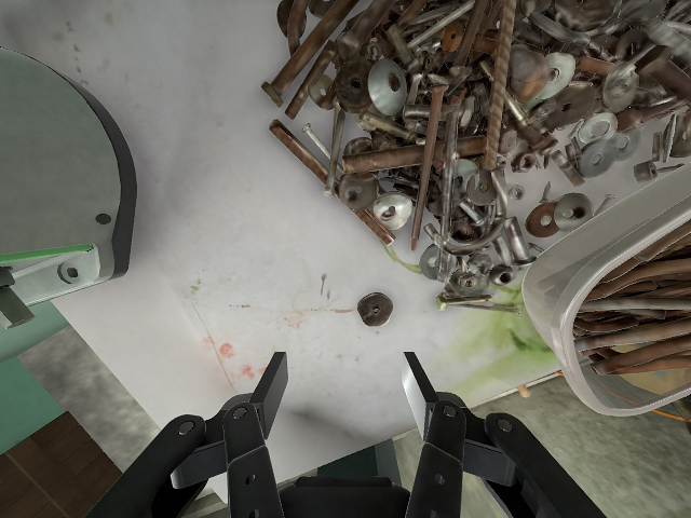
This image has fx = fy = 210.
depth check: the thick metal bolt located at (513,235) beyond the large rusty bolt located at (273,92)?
yep
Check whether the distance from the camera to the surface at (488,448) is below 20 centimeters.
yep
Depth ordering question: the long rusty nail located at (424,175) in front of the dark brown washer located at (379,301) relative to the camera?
yep
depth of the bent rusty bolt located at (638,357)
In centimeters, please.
14.5 centimeters
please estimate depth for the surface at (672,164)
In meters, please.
0.171 meters
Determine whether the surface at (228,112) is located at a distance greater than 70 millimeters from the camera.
yep
